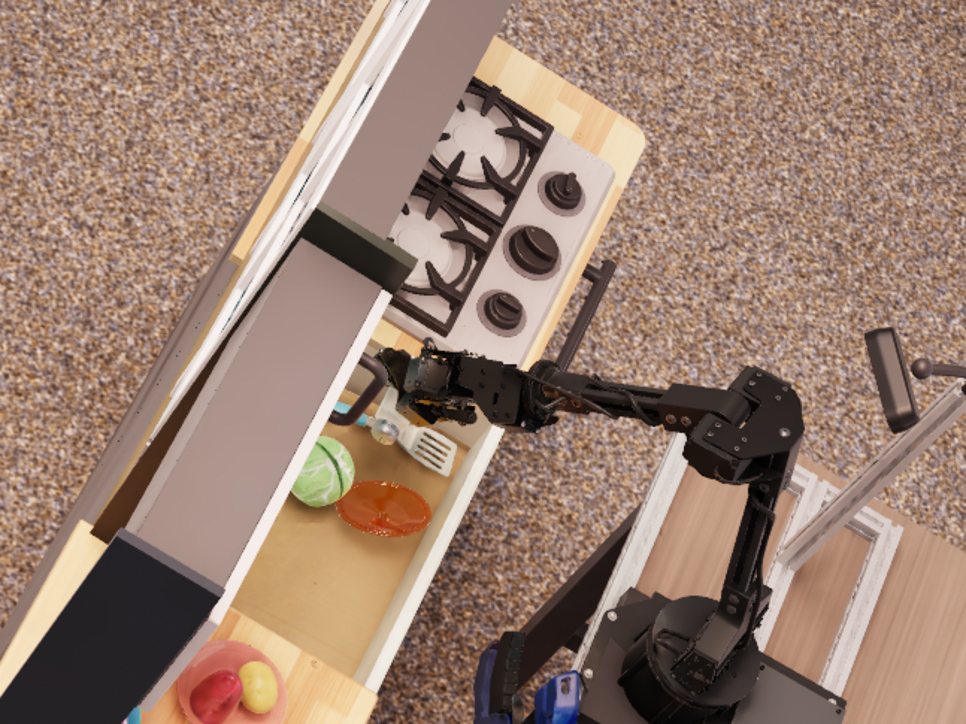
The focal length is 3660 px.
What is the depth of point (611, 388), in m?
2.962
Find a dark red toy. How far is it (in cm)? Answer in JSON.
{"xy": [212, 693], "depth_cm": 298.4}
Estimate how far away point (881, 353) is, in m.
3.003
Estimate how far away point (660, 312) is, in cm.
411.0
